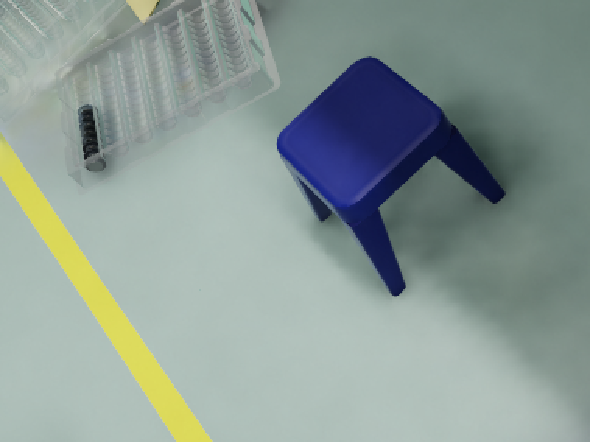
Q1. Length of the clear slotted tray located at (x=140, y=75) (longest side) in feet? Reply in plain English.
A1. Probably 1.4 feet.

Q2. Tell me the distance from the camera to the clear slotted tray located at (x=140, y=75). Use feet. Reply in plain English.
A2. It's 5.4 feet away.

